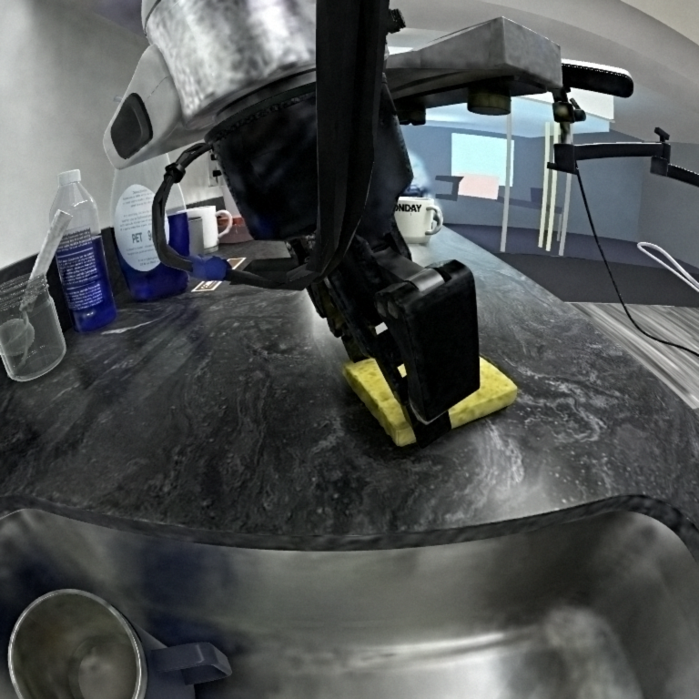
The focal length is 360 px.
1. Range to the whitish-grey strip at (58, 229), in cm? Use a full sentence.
The whitish-grey strip at (58, 229) lies at roughly 24.0 cm from the camera.
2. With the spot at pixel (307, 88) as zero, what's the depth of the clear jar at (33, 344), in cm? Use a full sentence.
The clear jar at (33, 344) is more remote from the camera than the spot at pixel (307, 88) by 14.3 cm.
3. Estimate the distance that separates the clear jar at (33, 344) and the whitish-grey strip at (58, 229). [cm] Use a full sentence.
Measured point to point, the clear jar at (33, 344) and the whitish-grey strip at (58, 229) are 10.5 cm apart.
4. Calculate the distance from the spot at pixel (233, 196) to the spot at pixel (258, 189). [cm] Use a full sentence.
From the spot at pixel (233, 196) to the spot at pixel (258, 189) it is 1.9 cm.
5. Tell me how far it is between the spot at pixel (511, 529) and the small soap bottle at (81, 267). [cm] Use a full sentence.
The estimated distance from the small soap bottle at (81, 267) to the spot at pixel (511, 529) is 42.7 cm.
